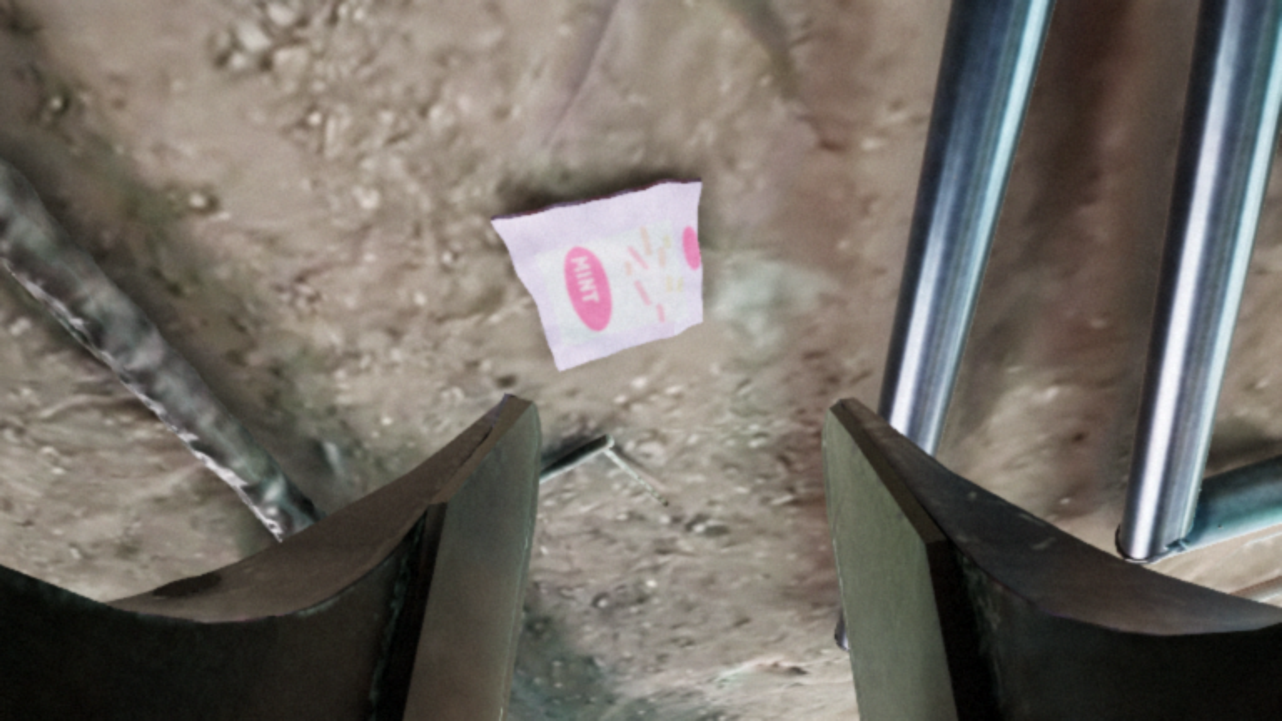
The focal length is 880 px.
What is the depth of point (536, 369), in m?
0.26
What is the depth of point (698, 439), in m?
0.28
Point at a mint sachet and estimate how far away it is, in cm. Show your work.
Location: (616, 246)
Edge pixels: (530, 292), (701, 256)
Size in the image = sqrt((701 - 530)**2 + (292 - 256)**2) = 175 px
Real size ~ 4.6 cm
Depth = focal length * real size / size in the image = 880 * 4.6 / 175 = 23.1 cm
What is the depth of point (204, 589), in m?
0.07
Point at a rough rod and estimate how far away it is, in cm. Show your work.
Location: (226, 443)
Edge pixels: (117, 376), (161, 336)
Size in the image = sqrt((161 - 117)**2 + (376 - 336)**2) = 59 px
Real size ~ 1.6 cm
Depth = focal length * real size / size in the image = 880 * 1.6 / 59 = 23.9 cm
